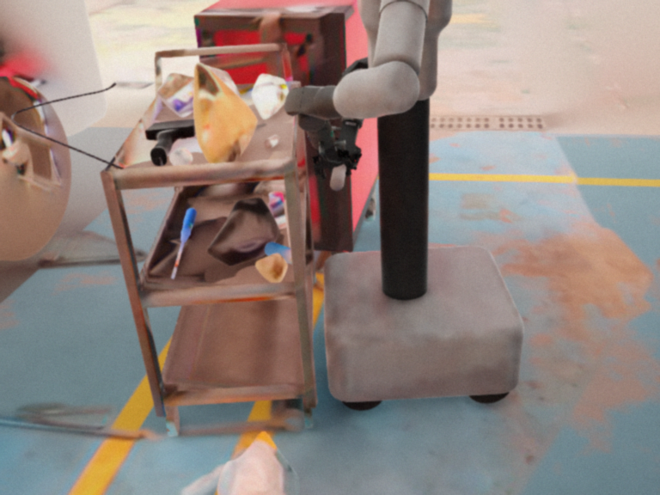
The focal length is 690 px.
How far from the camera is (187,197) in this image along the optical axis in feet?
7.156

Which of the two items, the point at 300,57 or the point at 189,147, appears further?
the point at 300,57

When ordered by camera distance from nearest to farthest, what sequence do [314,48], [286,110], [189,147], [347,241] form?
[286,110], [189,147], [314,48], [347,241]

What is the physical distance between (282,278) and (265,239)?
0.561 feet

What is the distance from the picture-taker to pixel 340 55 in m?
2.027

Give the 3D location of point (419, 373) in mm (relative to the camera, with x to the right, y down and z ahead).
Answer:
(234, 328, 1792)

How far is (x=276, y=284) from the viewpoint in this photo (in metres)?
1.610

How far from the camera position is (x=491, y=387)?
1818 mm

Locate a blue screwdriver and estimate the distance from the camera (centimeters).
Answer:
(191, 214), 200.5 centimeters

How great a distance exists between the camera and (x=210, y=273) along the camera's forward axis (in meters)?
1.751

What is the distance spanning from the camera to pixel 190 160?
154.9 cm

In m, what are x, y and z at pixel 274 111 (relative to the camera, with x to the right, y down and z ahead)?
(-0.151, -0.370, 1.871)

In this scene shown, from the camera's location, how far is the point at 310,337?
1.691 metres

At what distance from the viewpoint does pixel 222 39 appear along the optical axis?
206.3cm

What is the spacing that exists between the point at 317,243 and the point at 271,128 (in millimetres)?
646

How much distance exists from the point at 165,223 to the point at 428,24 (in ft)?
3.045

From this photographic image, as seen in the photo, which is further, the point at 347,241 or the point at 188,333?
the point at 347,241

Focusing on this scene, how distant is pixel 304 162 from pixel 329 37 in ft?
1.237
